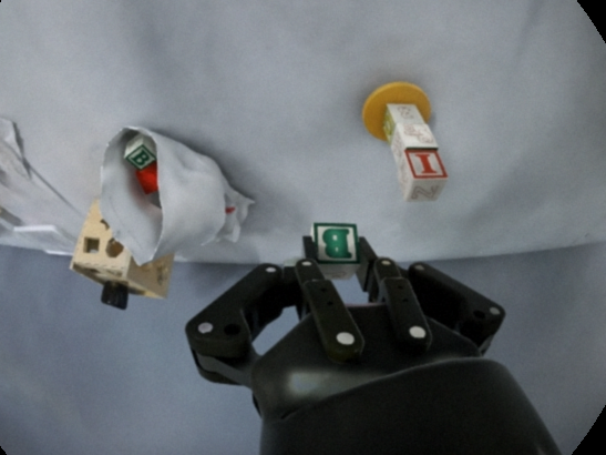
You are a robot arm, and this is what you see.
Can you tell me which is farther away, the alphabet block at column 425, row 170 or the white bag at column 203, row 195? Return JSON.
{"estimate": "white bag"}
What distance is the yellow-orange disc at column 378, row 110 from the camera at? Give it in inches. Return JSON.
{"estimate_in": 8.5}
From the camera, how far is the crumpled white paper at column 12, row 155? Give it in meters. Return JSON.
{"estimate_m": 0.212}
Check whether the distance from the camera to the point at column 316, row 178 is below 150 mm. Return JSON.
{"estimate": false}
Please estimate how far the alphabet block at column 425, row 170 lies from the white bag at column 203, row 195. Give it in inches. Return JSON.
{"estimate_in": 8.5}
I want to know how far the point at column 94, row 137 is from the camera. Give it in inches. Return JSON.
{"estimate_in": 9.3}
